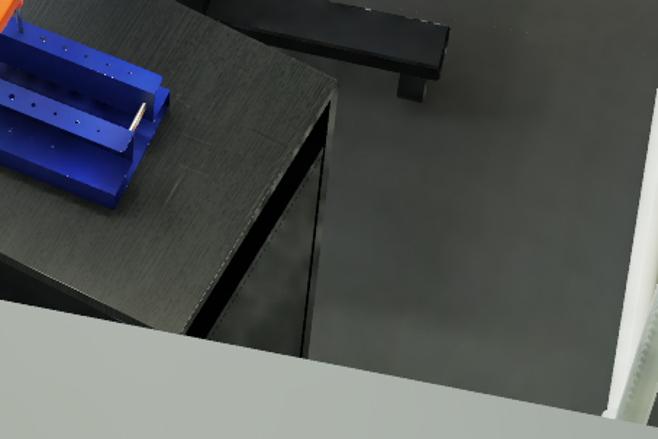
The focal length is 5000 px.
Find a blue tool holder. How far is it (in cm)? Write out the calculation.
Pixel: (90, 132)
Endpoints: (18, 172), (71, 40)
Apparent size = √((71 − 18)² + (172 − 40)²) = 142 px
Real size ≈ 13.0 cm
Distance = focal length × real size / apparent size = 5000 × 13.0 / 142 = 457.7 cm
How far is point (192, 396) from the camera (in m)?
2.54
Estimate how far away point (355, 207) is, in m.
5.63
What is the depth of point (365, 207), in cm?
562.7
